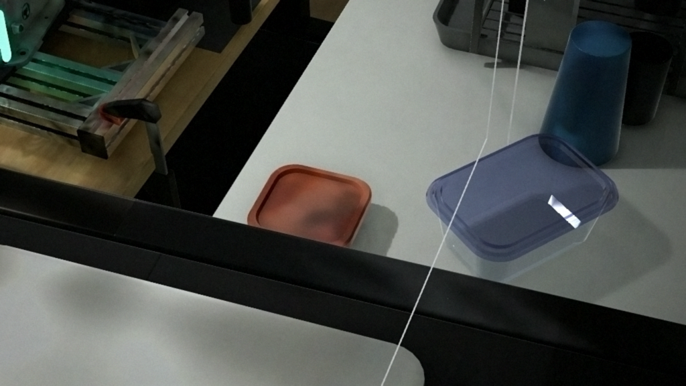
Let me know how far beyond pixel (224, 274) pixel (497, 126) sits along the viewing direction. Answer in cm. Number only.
58

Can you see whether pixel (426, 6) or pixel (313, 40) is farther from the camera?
pixel (313, 40)

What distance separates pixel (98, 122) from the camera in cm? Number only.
143

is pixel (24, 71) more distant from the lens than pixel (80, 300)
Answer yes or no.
yes

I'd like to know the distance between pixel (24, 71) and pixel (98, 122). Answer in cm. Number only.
15

